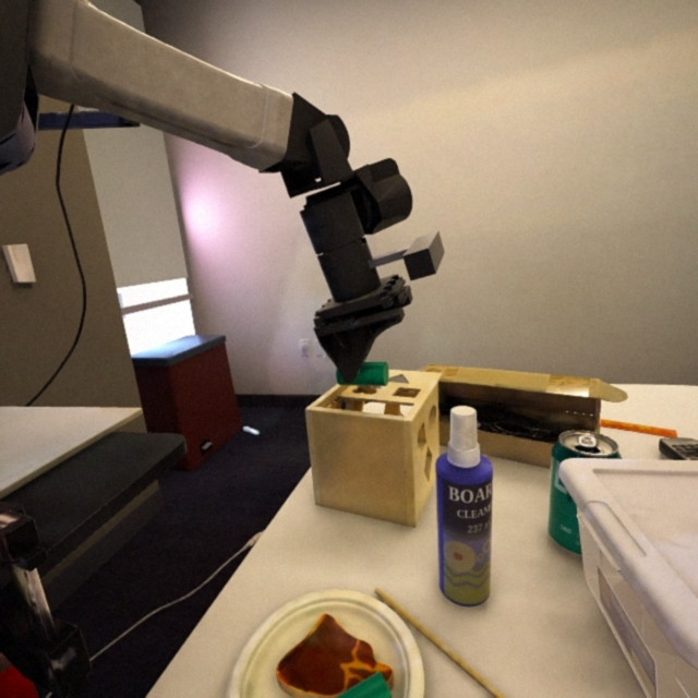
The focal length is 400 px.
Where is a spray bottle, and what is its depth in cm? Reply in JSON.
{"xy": [464, 496], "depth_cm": 34.3}
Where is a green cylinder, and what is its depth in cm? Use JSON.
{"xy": [372, 376], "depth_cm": 47.5}
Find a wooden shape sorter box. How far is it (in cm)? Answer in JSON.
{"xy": [351, 478], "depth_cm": 50.3}
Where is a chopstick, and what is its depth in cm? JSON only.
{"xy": [433, 640], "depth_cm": 34.1}
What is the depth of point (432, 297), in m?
2.40
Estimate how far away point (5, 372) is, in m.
1.18
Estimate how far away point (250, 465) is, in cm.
211.7
